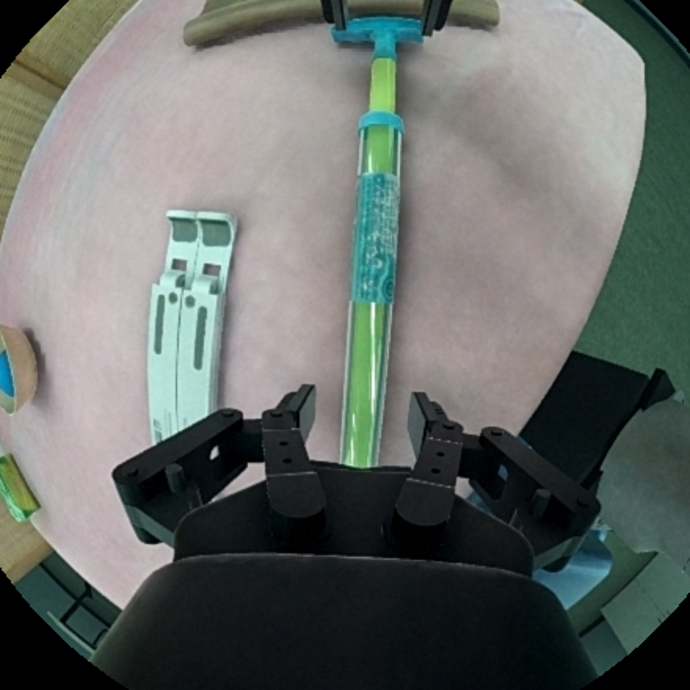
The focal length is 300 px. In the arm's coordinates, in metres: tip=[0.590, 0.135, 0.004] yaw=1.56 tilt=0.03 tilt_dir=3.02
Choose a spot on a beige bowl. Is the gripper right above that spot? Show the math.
Beige bowl: at (27, 386)
Spot straight below the gripper: (363, 393)
Error right in the image ≈ -0.385 m
Error up in the image ≈ -0.061 m (as if seen from straight overhead; perspective puts the point's pixel above the landing spot)
Image right, in the arm's axes = (cos(yaw), sin(yaw)) = (cos(1.56), sin(1.56)) = (0.011, 1.000)
Image up, in the arm's axes = (-sin(yaw), cos(yaw)) = (-1.000, 0.011)
Move = error right × image right + error up × image up = -0.385 × (0.011, 1.000) + (-0.061) × (-1.000, 0.011) = (0.057, -0.386) m
Goal = tip + move = (0.590, 0.135) + (0.057, -0.386) = (0.647, -0.251) m
Length of the move = √(0.057² + (-0.386)²) = 0.390 m
Lined up (within 0.02 m)? 0.390 ≥ 0.02, so no
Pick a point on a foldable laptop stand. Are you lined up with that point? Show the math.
Foldable laptop stand: at (201, 236)
Spot straight below the gripper: (363, 393)
Error right in the image ≈ -0.125 m
Error up in the image ≈ 0.095 m
Image right, in the arm's axes = (cos(yaw), sin(yaw)) = (cos(1.56), sin(1.56)) = (0.011, 1.000)
Image up, in the arm's axes = (-sin(yaw), cos(yaw)) = (-1.000, 0.011)
Move = error right × image right + error up × image up = -0.125 × (0.011, 1.000) + 0.095 × (-1.000, 0.011) = (-0.096, -0.124) m
Goal = tip + move = (0.590, 0.135) + (-0.096, -0.124) = (0.494, 0.011) m
Length of the move = √((-0.096)² + (-0.124)²) = 0.157 m
Lined up (within 0.02 m)? 0.157 ≥ 0.02, so no
